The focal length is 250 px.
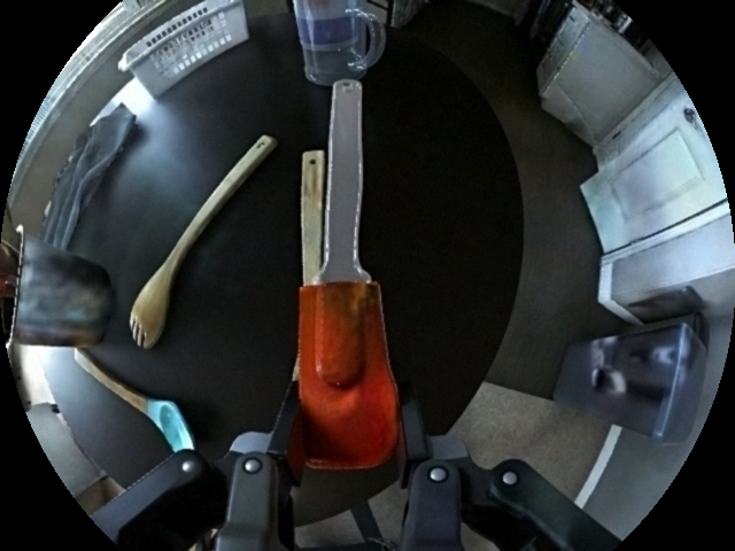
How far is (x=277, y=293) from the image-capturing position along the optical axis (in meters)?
0.233

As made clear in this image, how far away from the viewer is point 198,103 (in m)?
0.291

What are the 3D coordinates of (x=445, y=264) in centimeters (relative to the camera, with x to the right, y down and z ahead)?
(7.7, -1.1, 24.3)

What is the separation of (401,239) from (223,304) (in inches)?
7.58

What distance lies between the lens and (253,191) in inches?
10.04

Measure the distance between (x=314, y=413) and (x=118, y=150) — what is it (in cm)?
54.5

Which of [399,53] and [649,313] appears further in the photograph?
[649,313]

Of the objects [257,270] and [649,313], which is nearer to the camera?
[257,270]

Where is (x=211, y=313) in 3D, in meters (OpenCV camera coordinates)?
(-0.161, 0.040, 0.227)

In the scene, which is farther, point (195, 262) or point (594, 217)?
point (594, 217)

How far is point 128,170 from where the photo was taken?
0.869 ft

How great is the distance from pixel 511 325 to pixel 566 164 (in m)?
1.182

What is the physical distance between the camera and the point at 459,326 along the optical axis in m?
0.231

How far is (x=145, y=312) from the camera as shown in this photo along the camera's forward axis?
212 millimetres

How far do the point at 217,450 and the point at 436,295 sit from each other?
28.9cm

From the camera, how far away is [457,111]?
11.39 inches

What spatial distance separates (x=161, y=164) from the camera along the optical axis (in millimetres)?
265
